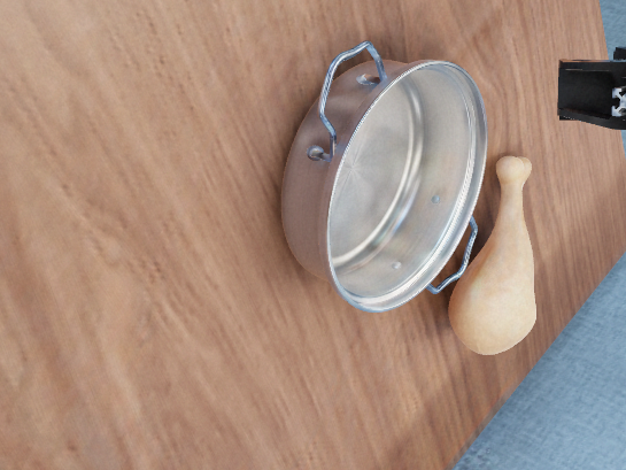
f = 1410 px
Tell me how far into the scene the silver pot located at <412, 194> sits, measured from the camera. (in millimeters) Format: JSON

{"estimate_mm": 582}

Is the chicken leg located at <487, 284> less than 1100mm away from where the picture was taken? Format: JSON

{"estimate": true}

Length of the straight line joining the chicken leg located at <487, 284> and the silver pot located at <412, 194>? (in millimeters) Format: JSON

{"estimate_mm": 61}

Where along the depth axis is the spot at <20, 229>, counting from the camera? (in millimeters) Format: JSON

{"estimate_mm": 429}

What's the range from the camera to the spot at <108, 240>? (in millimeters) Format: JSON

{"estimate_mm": 461}

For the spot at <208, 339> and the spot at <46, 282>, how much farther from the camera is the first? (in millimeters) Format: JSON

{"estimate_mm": 73}

